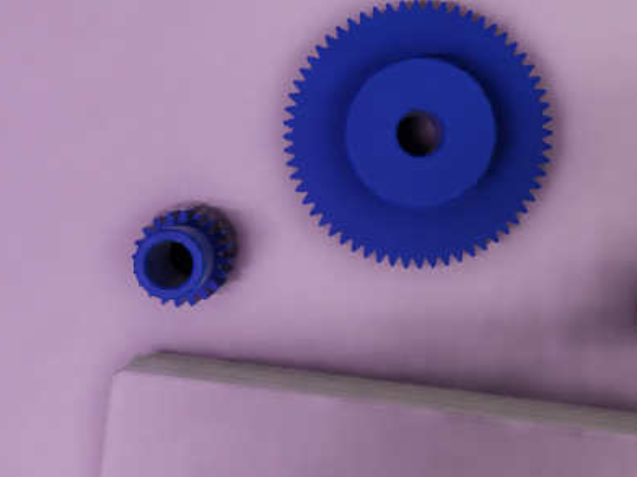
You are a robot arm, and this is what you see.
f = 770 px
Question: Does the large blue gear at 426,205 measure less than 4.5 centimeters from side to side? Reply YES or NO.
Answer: NO

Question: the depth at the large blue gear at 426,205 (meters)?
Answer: 0.169 meters

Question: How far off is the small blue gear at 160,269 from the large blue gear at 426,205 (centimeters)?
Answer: 6.3 centimeters

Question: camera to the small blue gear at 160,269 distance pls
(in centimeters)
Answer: 17.8 centimeters

